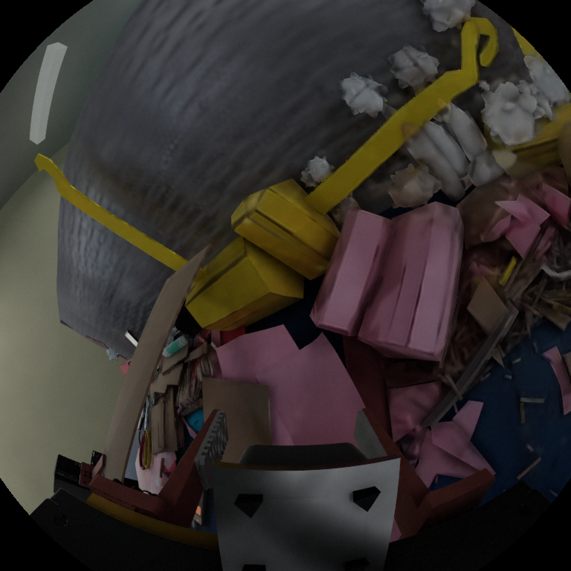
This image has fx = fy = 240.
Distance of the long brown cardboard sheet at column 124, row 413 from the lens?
20.0 cm

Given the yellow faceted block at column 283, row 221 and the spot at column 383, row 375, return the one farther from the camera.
the yellow faceted block at column 283, row 221

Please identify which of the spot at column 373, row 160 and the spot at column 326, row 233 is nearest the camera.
the spot at column 373, row 160

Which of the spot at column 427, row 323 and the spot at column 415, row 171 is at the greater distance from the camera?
the spot at column 415, row 171

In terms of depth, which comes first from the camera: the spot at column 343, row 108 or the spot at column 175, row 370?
the spot at column 343, row 108

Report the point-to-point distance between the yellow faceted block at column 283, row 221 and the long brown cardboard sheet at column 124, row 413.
29.2 cm

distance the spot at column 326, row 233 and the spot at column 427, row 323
16.1 cm

